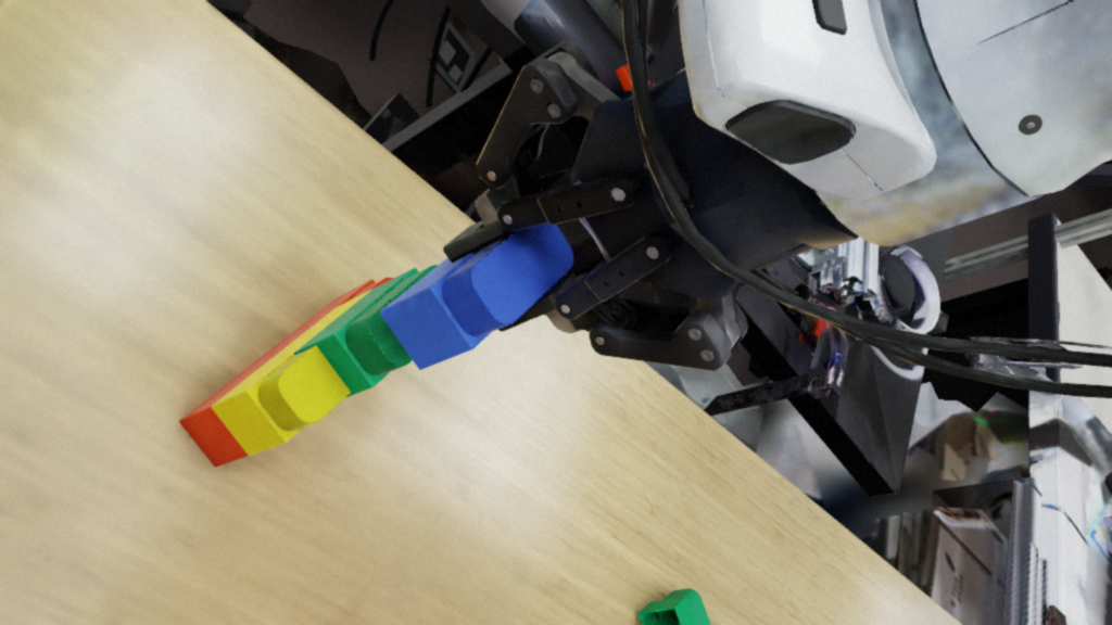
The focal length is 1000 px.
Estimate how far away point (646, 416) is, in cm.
76.3
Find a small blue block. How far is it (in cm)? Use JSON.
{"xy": [428, 315], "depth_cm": 40.8}
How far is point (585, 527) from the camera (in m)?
0.689
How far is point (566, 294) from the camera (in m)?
0.401
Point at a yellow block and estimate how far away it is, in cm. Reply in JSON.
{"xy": [289, 396], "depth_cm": 45.2}
